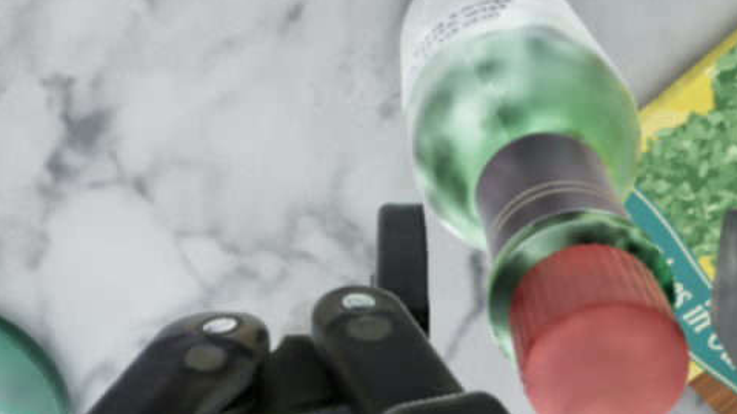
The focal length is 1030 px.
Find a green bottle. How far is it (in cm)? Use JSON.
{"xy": [517, 142], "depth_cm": 18.6}
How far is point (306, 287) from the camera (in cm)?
33.0
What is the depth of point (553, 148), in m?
0.181
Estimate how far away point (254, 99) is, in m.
0.306
